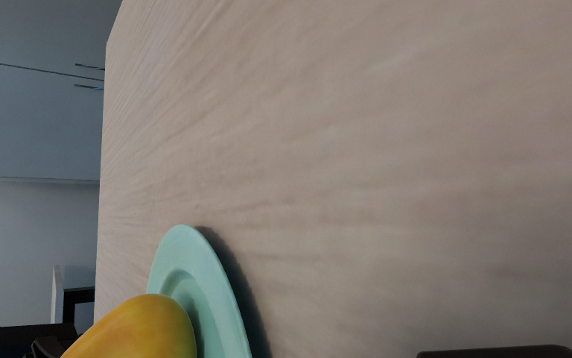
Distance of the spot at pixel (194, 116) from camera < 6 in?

No

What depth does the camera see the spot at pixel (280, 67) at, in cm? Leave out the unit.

18.9

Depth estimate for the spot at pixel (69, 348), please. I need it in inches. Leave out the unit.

9.0

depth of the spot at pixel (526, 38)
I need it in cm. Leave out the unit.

9.1

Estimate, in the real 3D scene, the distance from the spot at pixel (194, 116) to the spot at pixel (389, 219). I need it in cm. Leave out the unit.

21.4

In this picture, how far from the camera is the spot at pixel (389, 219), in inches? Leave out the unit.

4.9

